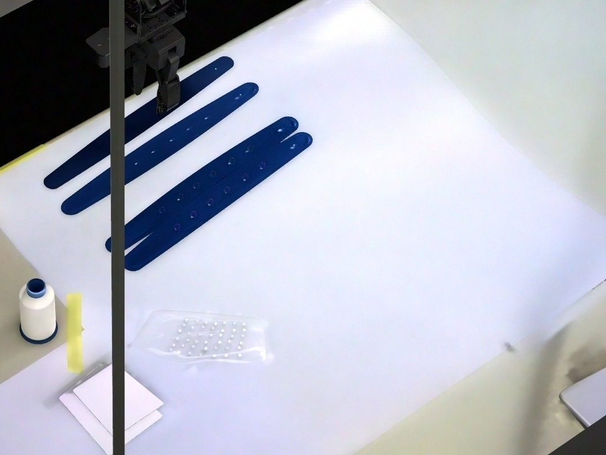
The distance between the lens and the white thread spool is 3.54 m.
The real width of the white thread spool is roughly 0.05 m.
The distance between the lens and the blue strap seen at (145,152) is 3.80 m.
